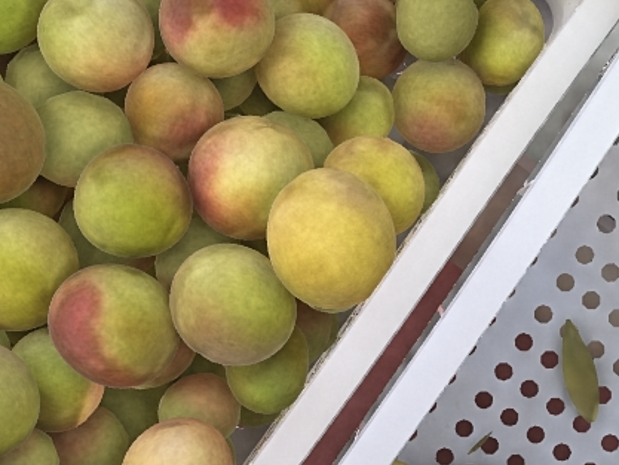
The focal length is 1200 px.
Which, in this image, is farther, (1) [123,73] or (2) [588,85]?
(2) [588,85]

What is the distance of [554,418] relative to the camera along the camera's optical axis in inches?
27.73

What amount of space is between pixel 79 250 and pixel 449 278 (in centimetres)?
35.9

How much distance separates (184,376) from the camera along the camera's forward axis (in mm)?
602

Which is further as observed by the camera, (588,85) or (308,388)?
(588,85)

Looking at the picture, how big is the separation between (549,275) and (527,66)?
0.131 m

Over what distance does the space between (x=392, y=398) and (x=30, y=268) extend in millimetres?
199

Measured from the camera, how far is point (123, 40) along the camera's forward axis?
1.877 ft

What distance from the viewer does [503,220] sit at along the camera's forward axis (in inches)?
27.29

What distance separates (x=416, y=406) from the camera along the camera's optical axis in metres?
0.436

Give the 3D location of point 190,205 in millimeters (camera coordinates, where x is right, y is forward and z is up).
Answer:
(-55, 566, 12)

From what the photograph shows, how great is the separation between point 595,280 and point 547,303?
0.032 meters

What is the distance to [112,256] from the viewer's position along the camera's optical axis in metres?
0.591

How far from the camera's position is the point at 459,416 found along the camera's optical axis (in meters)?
0.712

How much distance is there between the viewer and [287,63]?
0.594 meters

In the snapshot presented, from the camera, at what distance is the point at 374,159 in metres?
0.568

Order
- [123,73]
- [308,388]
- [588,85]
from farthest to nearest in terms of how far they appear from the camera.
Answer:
[588,85] > [123,73] > [308,388]

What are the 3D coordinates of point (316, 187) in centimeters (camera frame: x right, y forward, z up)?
(0.3, 52.8, 1.9)

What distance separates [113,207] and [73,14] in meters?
0.094

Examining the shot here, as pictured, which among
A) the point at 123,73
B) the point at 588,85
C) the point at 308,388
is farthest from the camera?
the point at 588,85

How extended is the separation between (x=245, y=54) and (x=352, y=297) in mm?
129

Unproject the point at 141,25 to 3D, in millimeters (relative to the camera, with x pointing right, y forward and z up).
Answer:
(-78, 579, 96)
